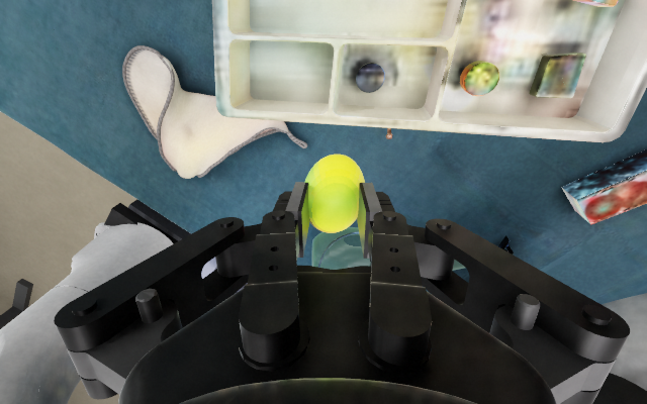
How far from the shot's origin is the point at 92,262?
0.47m

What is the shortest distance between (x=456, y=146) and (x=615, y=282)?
1.089 feet

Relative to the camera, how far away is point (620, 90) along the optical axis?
15.4cm

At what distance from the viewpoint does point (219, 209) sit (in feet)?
1.70

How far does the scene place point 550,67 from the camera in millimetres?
166

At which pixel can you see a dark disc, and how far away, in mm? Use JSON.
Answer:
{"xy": [367, 83], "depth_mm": 187}

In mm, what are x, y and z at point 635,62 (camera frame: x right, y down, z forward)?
(146, -66, 147)

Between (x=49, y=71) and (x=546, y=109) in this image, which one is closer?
(x=546, y=109)

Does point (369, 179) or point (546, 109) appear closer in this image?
point (546, 109)

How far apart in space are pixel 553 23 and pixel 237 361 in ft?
0.70

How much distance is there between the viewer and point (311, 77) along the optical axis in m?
0.20

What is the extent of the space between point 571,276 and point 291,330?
0.57 meters

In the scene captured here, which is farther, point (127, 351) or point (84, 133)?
point (84, 133)

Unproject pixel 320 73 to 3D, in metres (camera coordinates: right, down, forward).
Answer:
(-0.002, -0.080, 0.194)

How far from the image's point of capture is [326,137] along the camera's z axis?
1.422 feet

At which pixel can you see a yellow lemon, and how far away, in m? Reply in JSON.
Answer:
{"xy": [329, 203], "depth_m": 0.150}

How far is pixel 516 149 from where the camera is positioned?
15.86 inches

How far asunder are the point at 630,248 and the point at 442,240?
52.2 cm

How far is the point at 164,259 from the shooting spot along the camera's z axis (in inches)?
3.69
